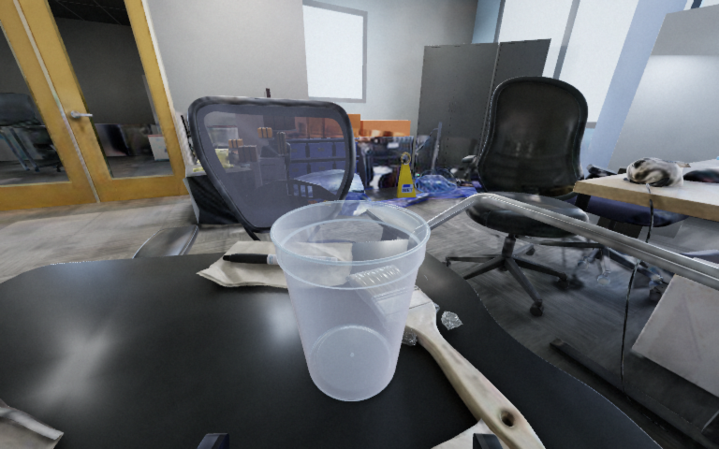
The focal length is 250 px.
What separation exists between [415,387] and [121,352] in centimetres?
22.7

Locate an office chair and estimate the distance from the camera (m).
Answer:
[233,141], 0.813 m

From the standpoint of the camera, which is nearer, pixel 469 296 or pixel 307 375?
pixel 307 375

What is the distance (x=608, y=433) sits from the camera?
0.485ft

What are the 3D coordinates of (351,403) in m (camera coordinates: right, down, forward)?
(-0.005, 0.116, 0.163)

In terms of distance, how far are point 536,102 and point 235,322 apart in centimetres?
173.2

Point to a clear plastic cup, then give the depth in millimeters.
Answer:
[320, 256], 195 millimeters

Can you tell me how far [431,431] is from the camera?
14.8cm

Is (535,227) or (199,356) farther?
(535,227)

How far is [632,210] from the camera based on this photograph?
1.286 meters

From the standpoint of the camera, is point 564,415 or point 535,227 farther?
point 535,227

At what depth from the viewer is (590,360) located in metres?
0.967

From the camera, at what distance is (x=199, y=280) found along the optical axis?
11.26 inches

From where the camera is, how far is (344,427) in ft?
0.491

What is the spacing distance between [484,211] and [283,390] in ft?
3.989

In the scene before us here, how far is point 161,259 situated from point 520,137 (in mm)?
1719

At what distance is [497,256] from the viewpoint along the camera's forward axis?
1462 millimetres

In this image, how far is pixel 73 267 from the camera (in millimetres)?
310

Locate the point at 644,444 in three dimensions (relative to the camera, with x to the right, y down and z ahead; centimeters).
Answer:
(16.2, 12.5, 14.3)
